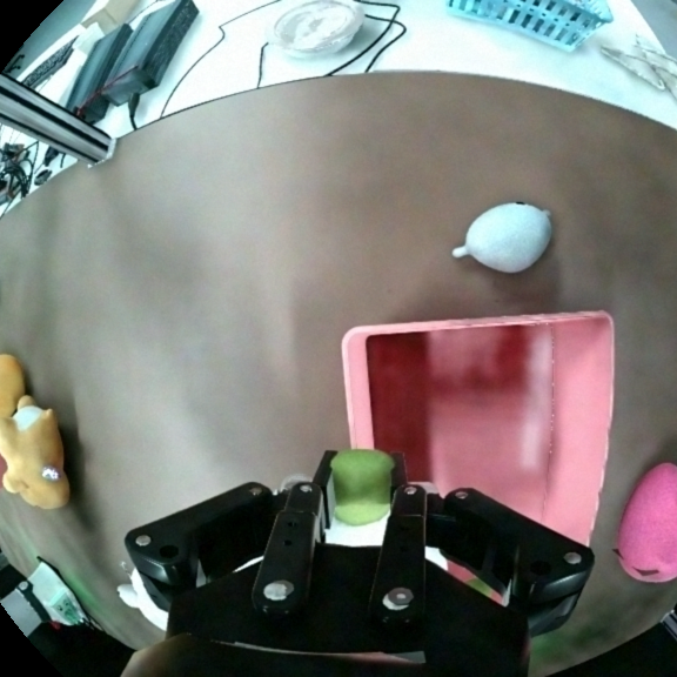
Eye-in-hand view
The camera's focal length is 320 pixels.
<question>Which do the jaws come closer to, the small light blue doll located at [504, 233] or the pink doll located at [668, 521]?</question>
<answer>The small light blue doll is nearest.</answer>
